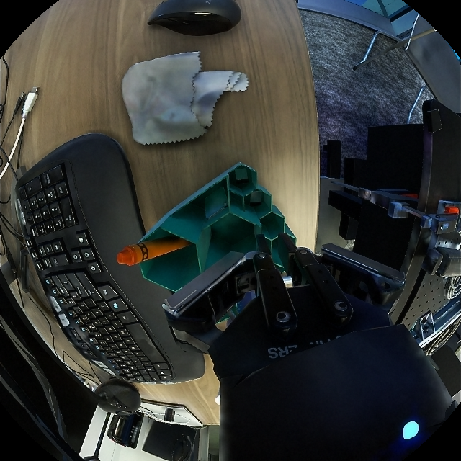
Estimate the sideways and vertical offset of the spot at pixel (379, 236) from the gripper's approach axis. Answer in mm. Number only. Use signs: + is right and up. (+307, -75)
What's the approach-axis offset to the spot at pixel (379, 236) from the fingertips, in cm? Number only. 18.8
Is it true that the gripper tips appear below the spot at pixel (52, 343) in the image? nope
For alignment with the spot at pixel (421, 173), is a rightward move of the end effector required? yep
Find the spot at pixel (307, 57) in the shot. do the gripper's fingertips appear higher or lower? lower
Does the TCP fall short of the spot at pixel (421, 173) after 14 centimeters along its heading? nope
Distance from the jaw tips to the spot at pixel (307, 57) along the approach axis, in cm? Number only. 6.1
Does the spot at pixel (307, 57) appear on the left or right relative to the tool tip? right
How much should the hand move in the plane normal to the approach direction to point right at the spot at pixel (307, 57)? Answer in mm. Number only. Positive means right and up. (+52, +200)
